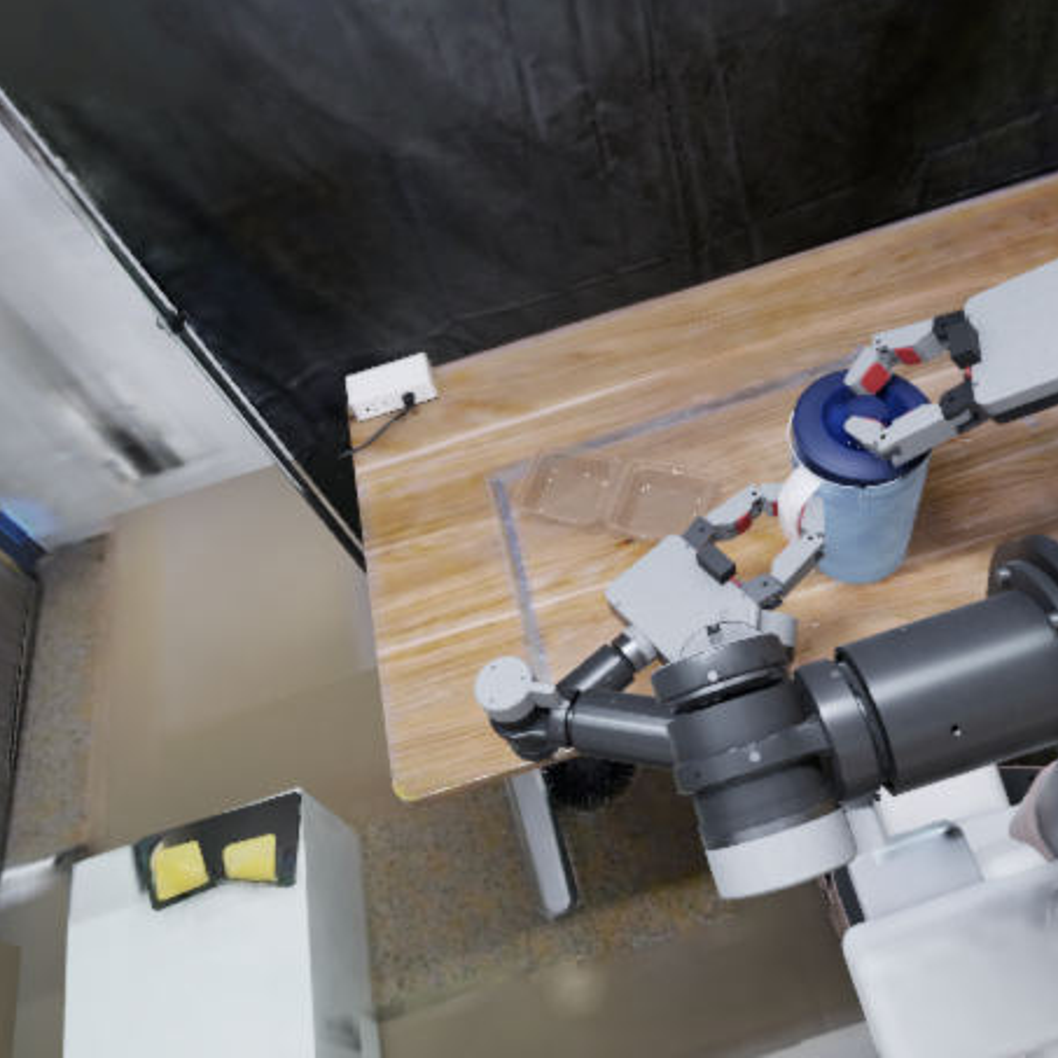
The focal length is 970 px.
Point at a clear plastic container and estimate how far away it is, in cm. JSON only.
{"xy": [575, 477], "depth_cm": 147.1}
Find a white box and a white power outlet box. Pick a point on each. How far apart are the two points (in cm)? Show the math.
White box: at (225, 841), depth ~ 181.3 cm
White power outlet box: at (400, 377), depth ~ 159.3 cm
Offset in the image plane ~ 92.1 cm
Depth offset = 181.3 - 159.3 = 22.0 cm
Straight-line distance = sqrt(offset in the image plane**2 + depth offset**2) = sqrt(92.1**2 + 22.0**2) = 94.7 cm
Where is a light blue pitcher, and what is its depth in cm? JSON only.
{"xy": [860, 531], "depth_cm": 114.6}
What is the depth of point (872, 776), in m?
0.61
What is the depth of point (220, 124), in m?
1.23
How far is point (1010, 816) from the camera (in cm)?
127.1
